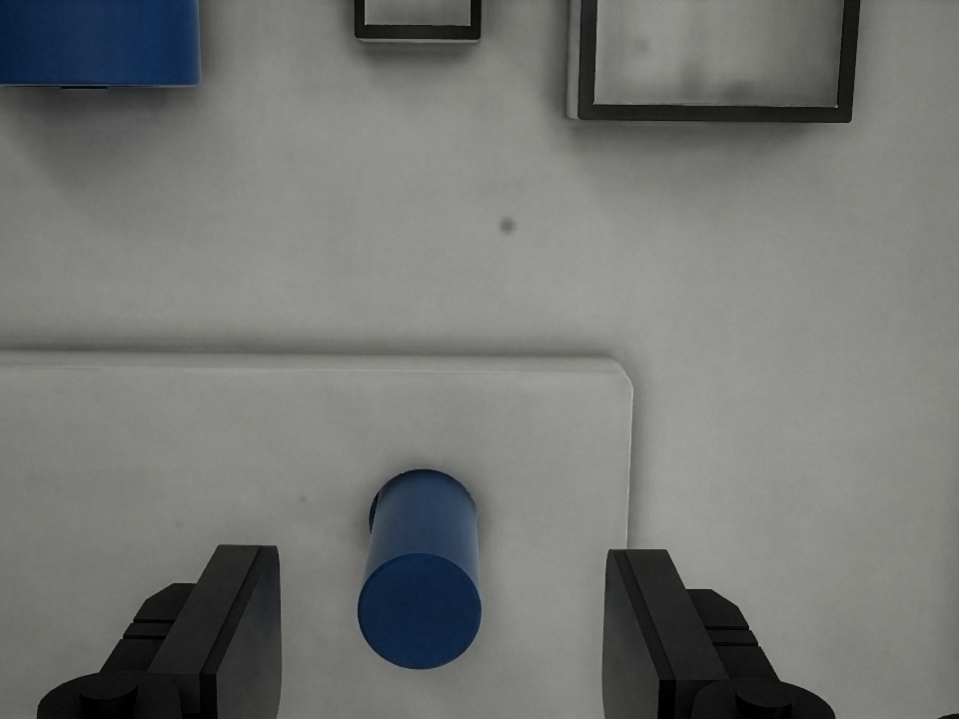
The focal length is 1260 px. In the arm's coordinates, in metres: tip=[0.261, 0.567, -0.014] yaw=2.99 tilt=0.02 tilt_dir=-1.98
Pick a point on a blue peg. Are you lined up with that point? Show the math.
Blue peg: at (415, 543)
Spot straight below the gripper: (442, 602)
Error right in the picture ~ -0.004 m
Error up in the picture ~ 0.006 m
Picture right, in the arm's axes = (cos(yaw), sin(yaw)) = (cos(2.99), sin(2.99)) = (-0.989, 0.151)
Picture up, in the arm's axes = (-sin(yaw), cos(yaw)) = (-0.151, -0.989)
Move = error right * picture right + error up * picture up = -0.004 * (-0.989, 0.151) + 0.006 * (-0.151, -0.989) = (0.003, -0.007) m
New position = tip + move = (0.261, 0.567) + (0.003, -0.007) = (0.264, 0.560) m
Length of the move = sqrt(0.003**2 + (-0.007)**2) = 0.008 m
Lined up (within 0.02 m)? 0.008 < 0.02, so yes
